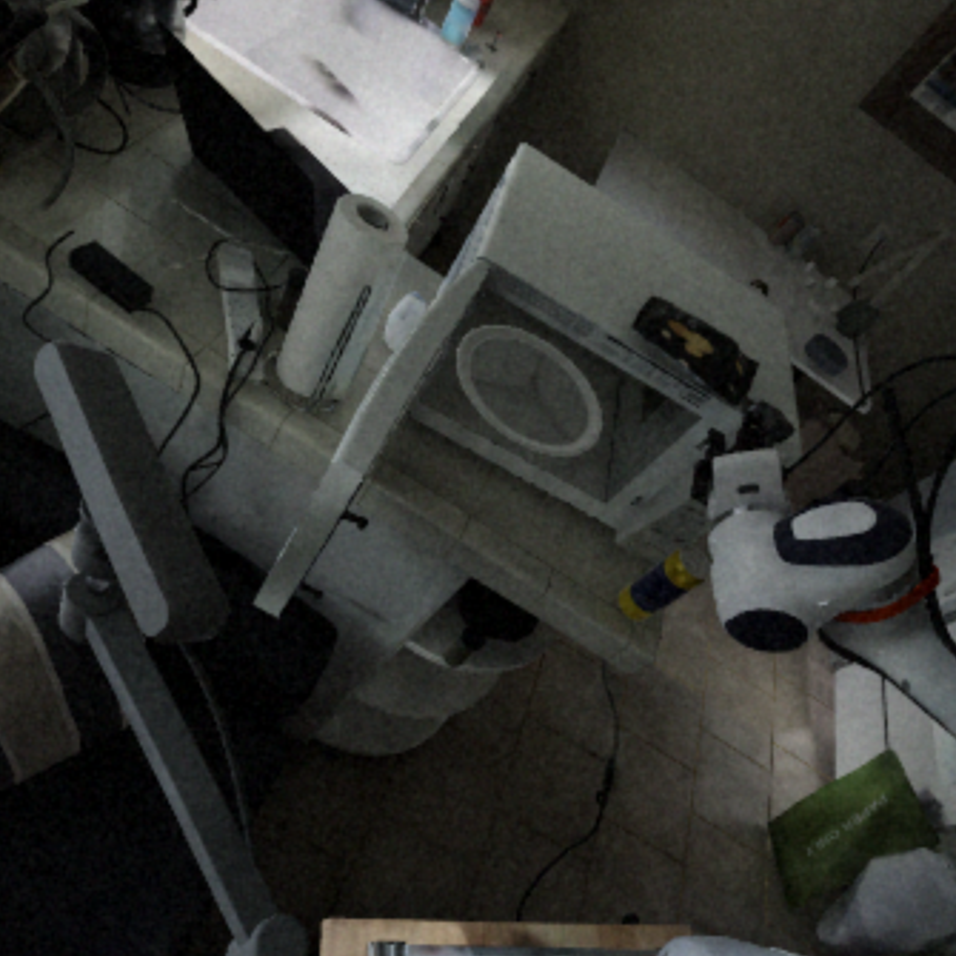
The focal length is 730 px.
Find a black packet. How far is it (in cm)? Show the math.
Position in the image: (692, 346)
Edges: (639, 313), (752, 384)
Apparent size = sqrt((752 - 639)^2 + (384 - 313)^2) = 133 px
Physical size ≈ 18.0 cm
Distance = focal length * physical size / apparent size = 730 * 18.0 / 133 = 98.8 cm
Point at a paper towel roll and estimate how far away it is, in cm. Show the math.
Position in the image: (323, 343)
Edges: (302, 289), (376, 323)
Apparent size = sqrt((376 - 302)^2 + (323 - 289)^2) = 81 px
Physical size ≈ 10.6 cm
Distance = focal length * physical size / apparent size = 730 * 10.6 / 81 = 95.5 cm
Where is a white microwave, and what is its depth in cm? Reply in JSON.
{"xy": [595, 278], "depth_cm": 100.2}
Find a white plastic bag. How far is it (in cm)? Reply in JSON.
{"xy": [874, 920], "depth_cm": 194.1}
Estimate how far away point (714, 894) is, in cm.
209.9
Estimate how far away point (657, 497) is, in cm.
113.4
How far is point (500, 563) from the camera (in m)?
1.091
